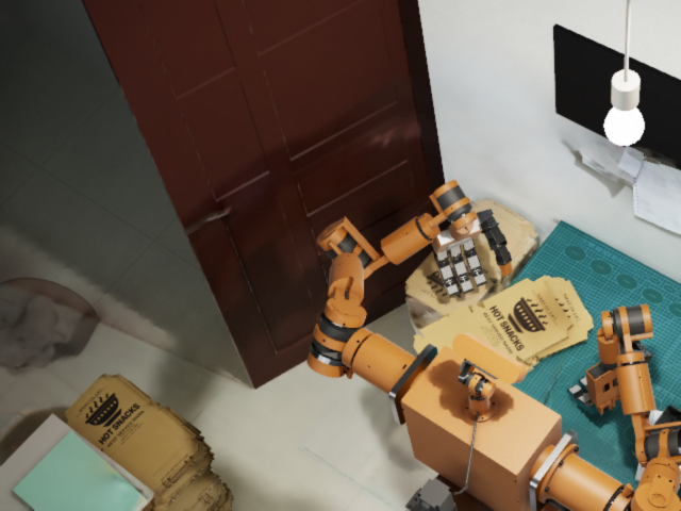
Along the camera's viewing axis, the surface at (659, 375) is 3.6 meters out.
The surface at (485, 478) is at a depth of 3.0 meters.
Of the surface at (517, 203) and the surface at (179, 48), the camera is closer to the surface at (179, 48).
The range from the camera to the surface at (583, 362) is 3.6 meters.
